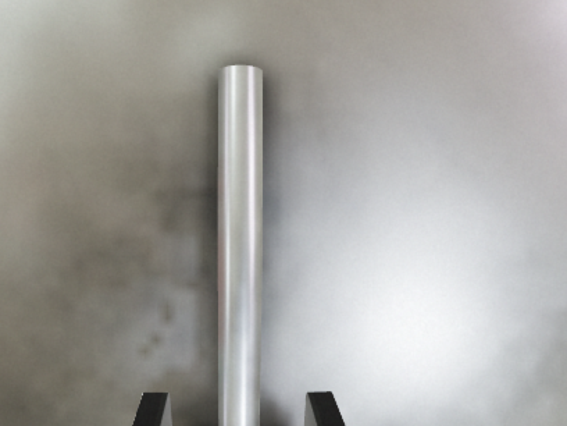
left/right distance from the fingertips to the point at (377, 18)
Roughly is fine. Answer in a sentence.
To be in line with the point at (377, 18), the fingertips should slide 6 cm right.

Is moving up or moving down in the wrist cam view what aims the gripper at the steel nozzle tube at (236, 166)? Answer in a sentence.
In the camera picture, the vertical way to aim at the steel nozzle tube is up.

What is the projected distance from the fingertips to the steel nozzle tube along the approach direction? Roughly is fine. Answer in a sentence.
Along where the gripper points, the separation between its tips and the steel nozzle tube is 7 cm.

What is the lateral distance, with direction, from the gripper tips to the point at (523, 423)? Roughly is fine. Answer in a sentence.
The lateral move that lines the hand up with the point at (523, 423) is 16 cm right.

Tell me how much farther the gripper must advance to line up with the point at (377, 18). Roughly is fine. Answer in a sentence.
In the gripper's forward direction, the gap from the tips to the point at (377, 18) measures 9 cm.

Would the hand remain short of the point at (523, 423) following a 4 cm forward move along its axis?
yes

